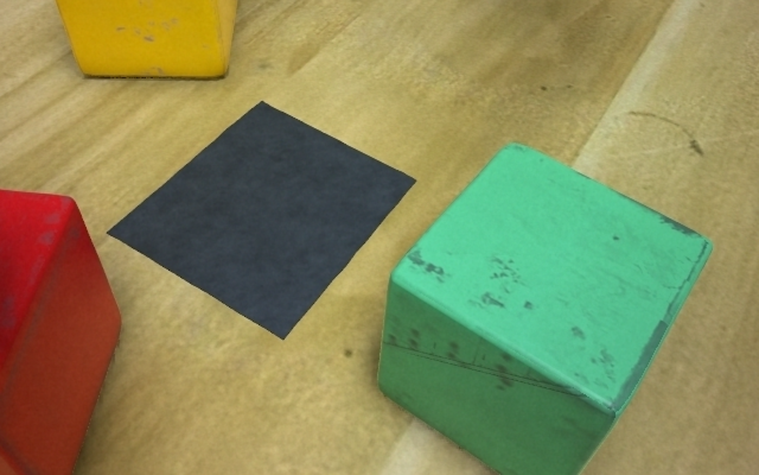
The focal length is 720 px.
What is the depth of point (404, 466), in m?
0.135
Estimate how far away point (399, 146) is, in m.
0.189
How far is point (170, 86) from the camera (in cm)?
19.9
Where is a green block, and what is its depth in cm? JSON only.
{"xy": [529, 335], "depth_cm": 10.7}
